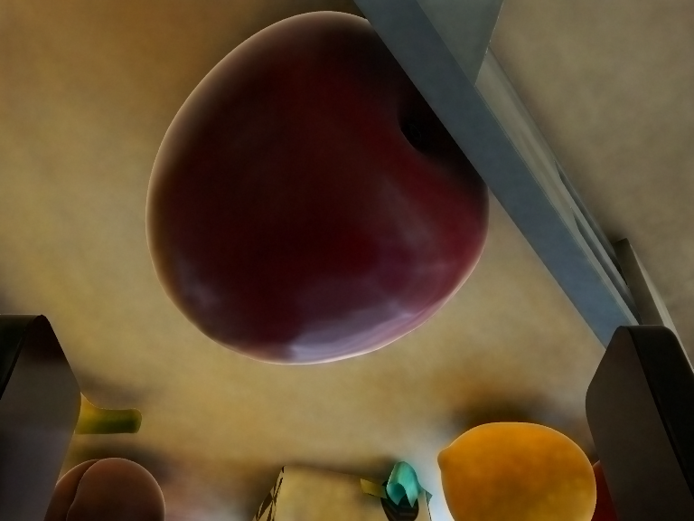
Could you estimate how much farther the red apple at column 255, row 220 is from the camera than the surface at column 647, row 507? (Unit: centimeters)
3.7 cm
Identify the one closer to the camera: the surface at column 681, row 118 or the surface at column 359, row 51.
the surface at column 359, row 51
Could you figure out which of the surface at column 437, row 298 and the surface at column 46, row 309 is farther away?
the surface at column 46, row 309
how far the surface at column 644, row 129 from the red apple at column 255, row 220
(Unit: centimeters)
11.8 cm
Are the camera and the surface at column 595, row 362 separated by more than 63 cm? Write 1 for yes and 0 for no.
0
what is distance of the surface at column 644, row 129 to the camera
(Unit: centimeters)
17.9 cm
